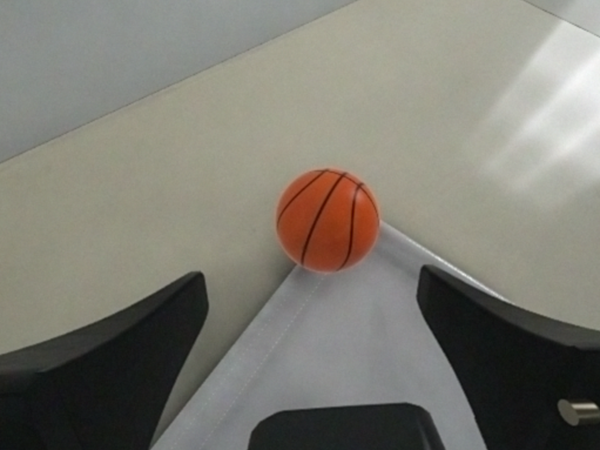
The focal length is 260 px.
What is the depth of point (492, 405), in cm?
7.9
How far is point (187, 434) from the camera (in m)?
0.13
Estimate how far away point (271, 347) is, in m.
0.15
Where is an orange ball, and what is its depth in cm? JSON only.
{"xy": [345, 228], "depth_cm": 12.4}
